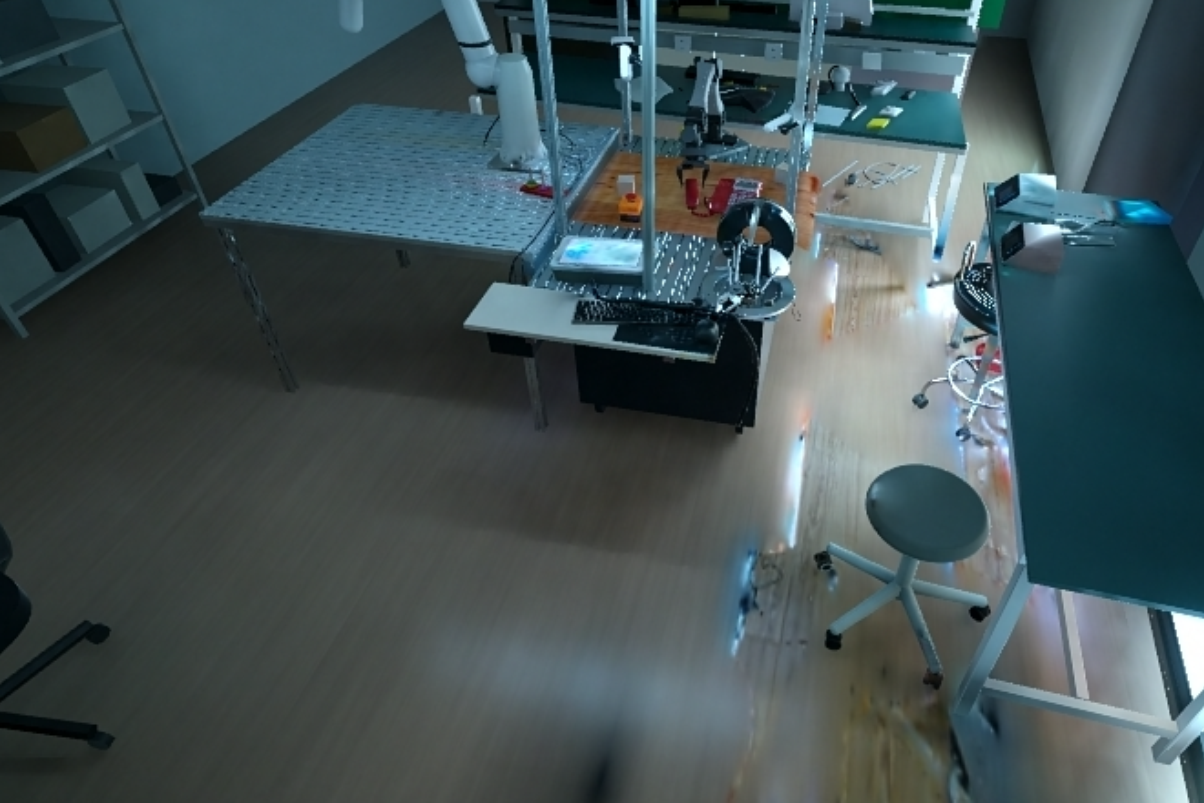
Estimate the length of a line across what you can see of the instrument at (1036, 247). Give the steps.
Physical size ≈ 21.0 cm
Edge pixels: (1000, 244), (1063, 250)
Apparent size = √((1063 − 1000)² + (250 − 244)²) = 63 px
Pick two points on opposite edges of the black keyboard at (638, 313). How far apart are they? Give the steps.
Physical size ≈ 35.7 cm
Edge pixels: (574, 311), (694, 315)
Apparent size = √((694 − 574)² + (315 − 311)²) = 120 px
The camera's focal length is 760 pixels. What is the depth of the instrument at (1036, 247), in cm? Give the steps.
Depth = focal length × physical size / apparent size = 760 × 21.0 / 63 = 253.3 cm
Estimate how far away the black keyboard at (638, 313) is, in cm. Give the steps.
Depth = focal length × physical size / apparent size = 760 × 35.7 / 120 = 226.1 cm
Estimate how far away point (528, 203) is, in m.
2.681
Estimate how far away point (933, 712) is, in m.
2.134
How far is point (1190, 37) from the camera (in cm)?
292.5
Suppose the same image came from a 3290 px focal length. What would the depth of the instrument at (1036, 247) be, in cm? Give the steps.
Depth = focal length × physical size / apparent size = 3290 × 21.0 / 63 = 1096.7 cm
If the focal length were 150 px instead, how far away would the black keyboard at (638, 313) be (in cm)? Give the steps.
Depth = focal length × physical size / apparent size = 150 × 35.7 / 120 = 44.6 cm
